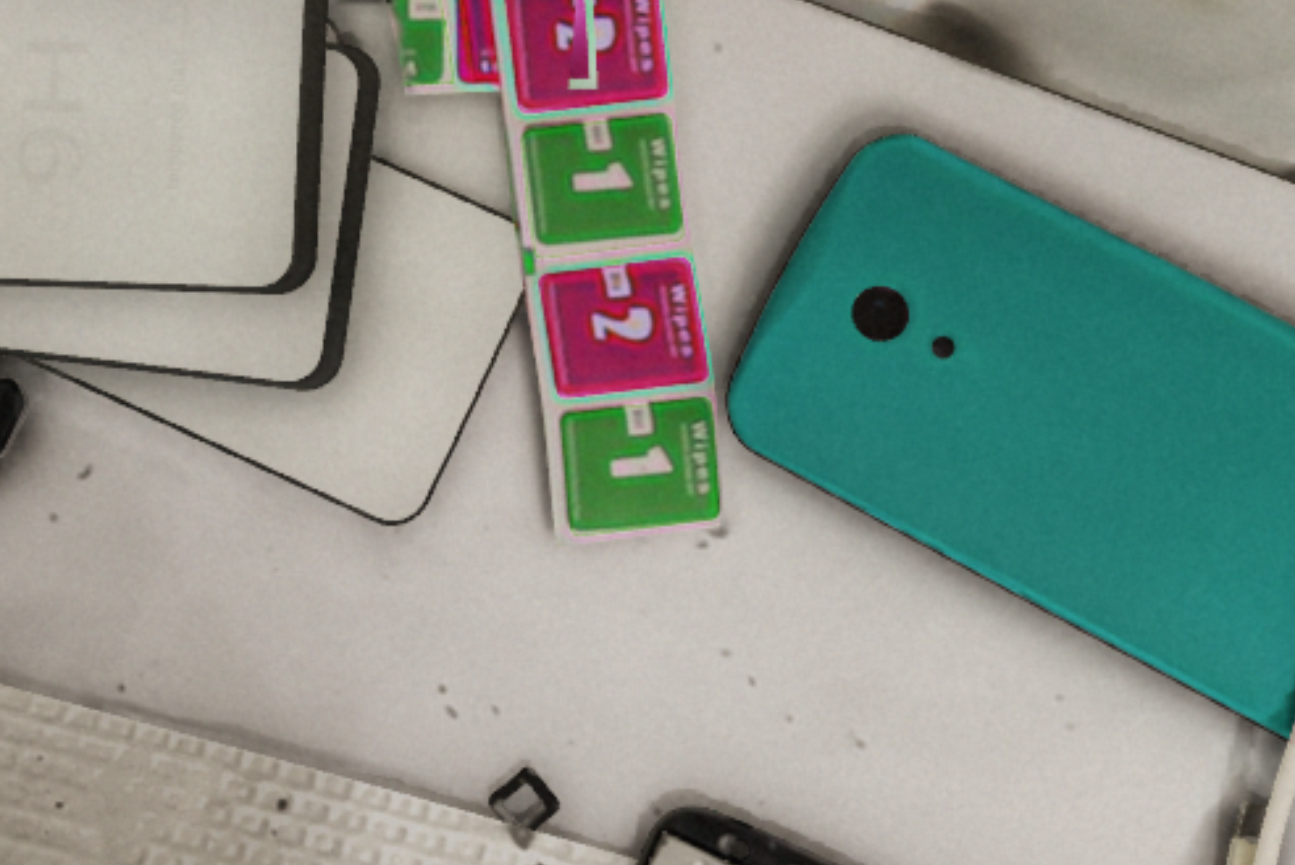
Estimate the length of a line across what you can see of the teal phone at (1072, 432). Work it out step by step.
Physical span ≈ 7.3 cm
Endpoints: (992, 583), (1165, 260)
Span in the image = sqrt((1165 - 992)^2 + (583 - 260)^2) = 366 px
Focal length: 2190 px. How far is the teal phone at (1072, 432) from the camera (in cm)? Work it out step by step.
Distance from the camera = focal length * physical span / span in the image = 2190 * 7.3 / 366 = 43.7 cm
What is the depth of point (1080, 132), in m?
0.444
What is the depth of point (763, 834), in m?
0.422
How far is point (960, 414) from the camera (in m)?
0.426
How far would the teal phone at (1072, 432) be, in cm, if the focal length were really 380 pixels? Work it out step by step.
Distance from the camera = focal length * physical span / span in the image = 380 * 7.3 / 366 = 7.6 cm
